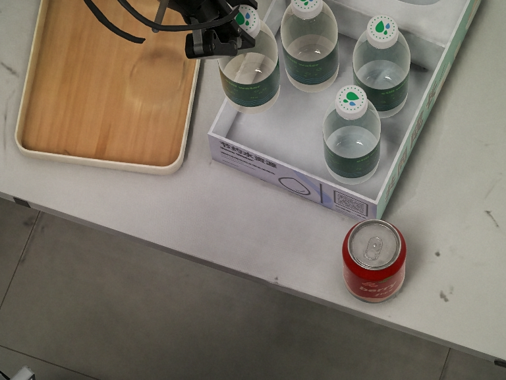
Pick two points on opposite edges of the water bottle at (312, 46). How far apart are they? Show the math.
Real size ≈ 6.0 cm
Opposite edges: (282, 50), (338, 44)
Size in the image = √((338 − 282)² + (50 − 44)²) = 56 px
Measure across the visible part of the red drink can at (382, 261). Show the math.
Real size ≈ 6.4 cm
Opposite edges: (342, 261), (405, 261)
Size in the image = 405 − 342 = 63 px
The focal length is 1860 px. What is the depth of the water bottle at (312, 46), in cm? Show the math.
Depth = focal length × real size / size in the image = 1860 × 6.0 / 56 = 199.3 cm
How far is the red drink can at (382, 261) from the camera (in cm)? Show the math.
Depth = focal length × real size / size in the image = 1860 × 6.4 / 63 = 189.0 cm
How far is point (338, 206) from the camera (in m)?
2.007
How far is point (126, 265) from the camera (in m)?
2.576
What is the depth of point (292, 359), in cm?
252.1
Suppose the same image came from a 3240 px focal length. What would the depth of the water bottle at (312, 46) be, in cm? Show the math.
Depth = focal length × real size / size in the image = 3240 × 6.0 / 56 = 347.1 cm
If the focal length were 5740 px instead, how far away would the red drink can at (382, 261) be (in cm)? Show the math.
Depth = focal length × real size / size in the image = 5740 × 6.4 / 63 = 583.1 cm
